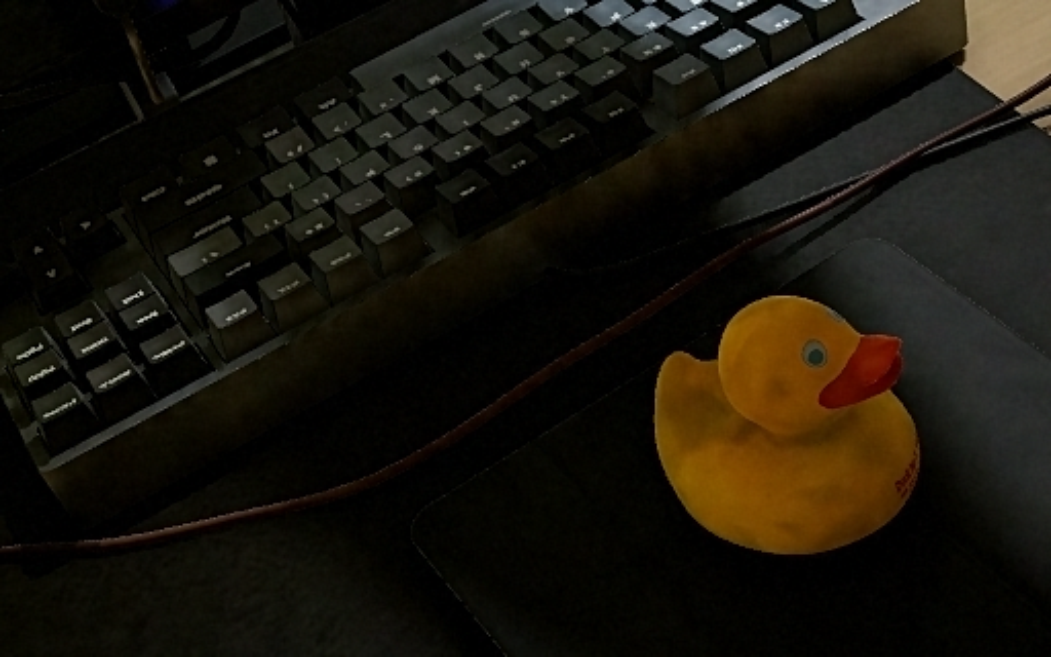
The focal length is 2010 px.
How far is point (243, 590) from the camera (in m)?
0.606
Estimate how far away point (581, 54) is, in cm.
71.1
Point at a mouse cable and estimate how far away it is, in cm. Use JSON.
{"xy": [13, 551], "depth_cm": 63.9}
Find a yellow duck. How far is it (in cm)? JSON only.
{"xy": [768, 483], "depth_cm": 53.3}
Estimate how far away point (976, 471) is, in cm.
55.1
